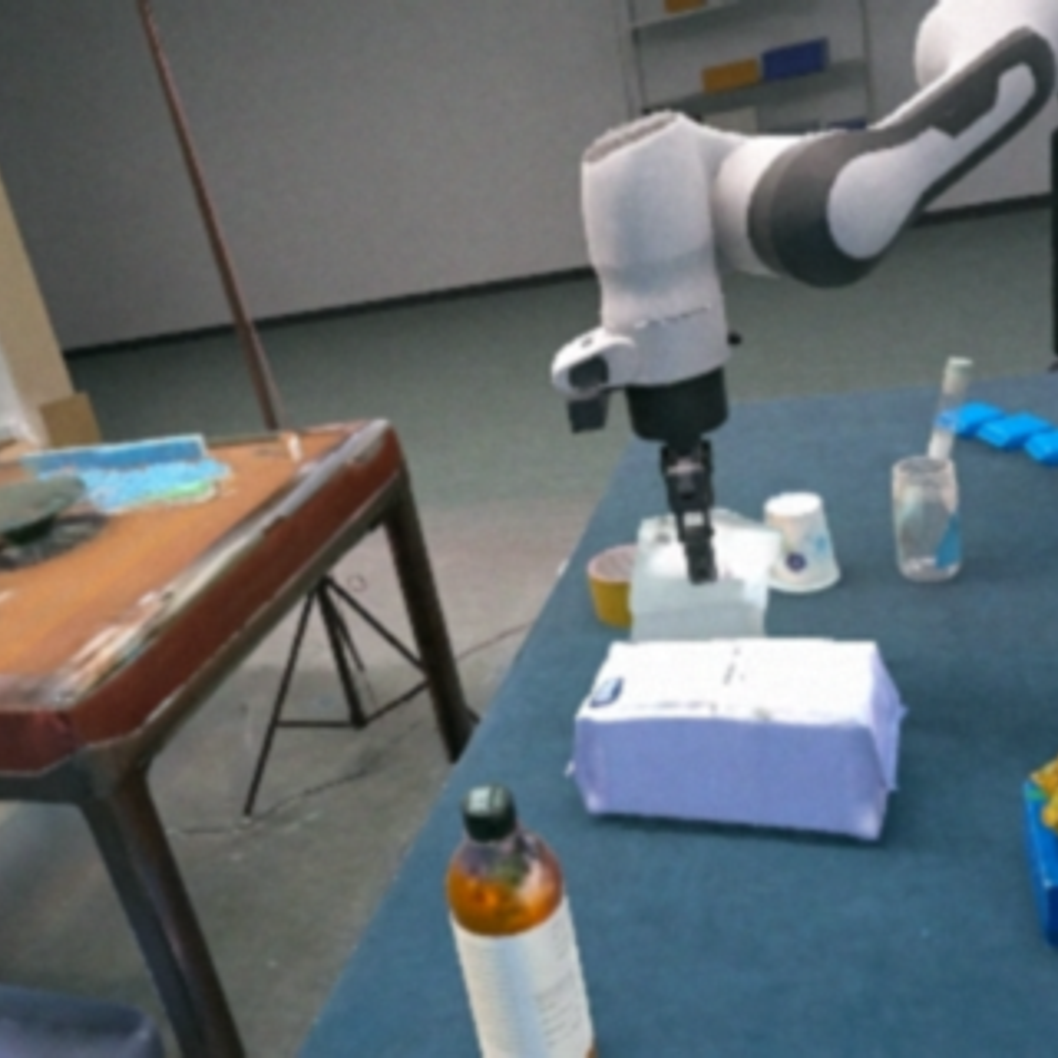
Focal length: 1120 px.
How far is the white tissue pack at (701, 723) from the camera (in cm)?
77.8
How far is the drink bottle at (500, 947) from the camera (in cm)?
61.8
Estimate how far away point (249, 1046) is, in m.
1.732
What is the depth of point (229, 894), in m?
2.089
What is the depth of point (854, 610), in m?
1.080
